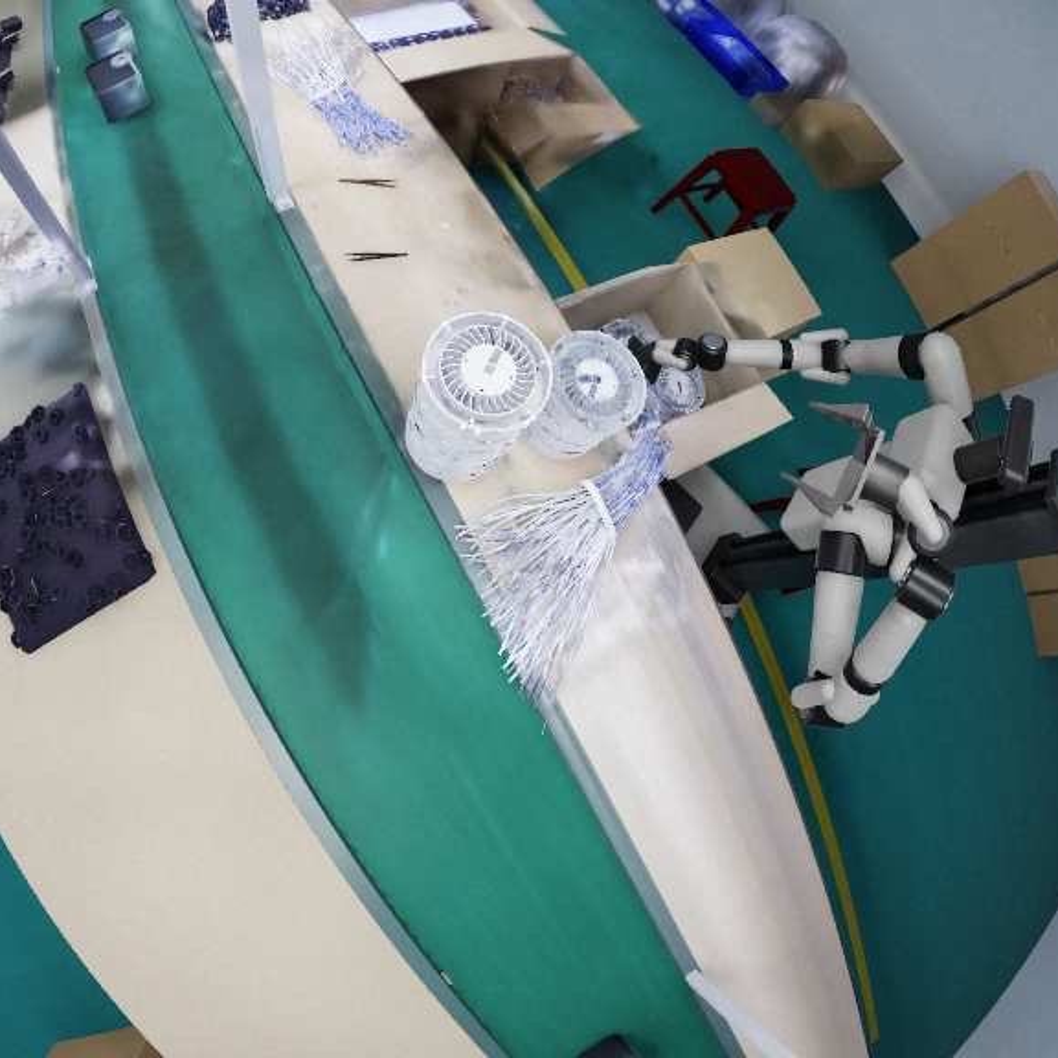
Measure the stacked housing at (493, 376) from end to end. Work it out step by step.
True span ~ 16.3 cm
Endpoints: (420, 376), (552, 376)
Span in the image = 552 - 420 = 132 px
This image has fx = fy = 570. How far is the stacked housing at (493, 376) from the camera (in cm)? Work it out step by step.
Depth = focal length * true span / span in the image = 570 * 16.3 / 132 = 70.4 cm
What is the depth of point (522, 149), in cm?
153.9
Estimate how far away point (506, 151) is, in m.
1.783
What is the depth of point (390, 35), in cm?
119.3
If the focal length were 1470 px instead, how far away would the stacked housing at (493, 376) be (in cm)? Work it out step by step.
Depth = focal length * true span / span in the image = 1470 * 16.3 / 132 = 181.5 cm
